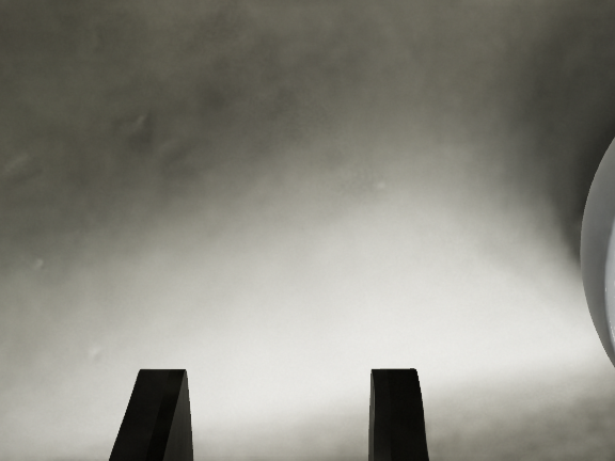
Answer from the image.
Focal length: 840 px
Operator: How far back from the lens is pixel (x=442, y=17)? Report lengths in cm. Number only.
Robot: 22.7
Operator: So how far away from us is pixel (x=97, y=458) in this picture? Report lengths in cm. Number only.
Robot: 24.3
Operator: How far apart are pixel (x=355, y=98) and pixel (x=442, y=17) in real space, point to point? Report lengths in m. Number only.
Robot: 0.032
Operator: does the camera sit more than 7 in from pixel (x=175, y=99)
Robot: yep
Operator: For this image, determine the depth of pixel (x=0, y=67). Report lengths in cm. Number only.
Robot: 21.7
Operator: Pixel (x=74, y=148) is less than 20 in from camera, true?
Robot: yep
